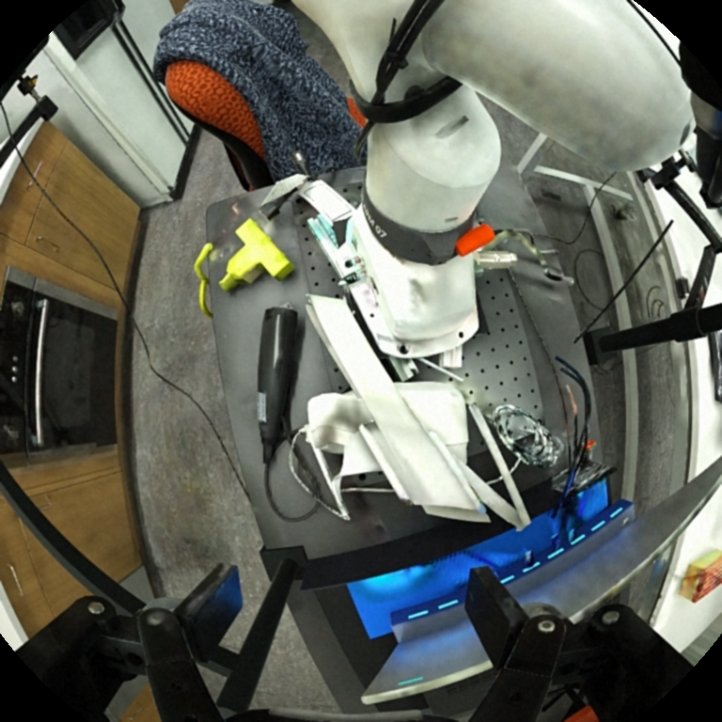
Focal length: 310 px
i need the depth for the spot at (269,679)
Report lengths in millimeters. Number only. 993
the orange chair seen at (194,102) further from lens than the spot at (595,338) no
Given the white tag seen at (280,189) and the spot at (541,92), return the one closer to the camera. spot at (541,92)
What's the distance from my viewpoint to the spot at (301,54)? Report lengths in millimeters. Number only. 447
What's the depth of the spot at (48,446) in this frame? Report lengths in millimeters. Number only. 601
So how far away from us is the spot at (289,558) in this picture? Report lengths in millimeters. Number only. 396
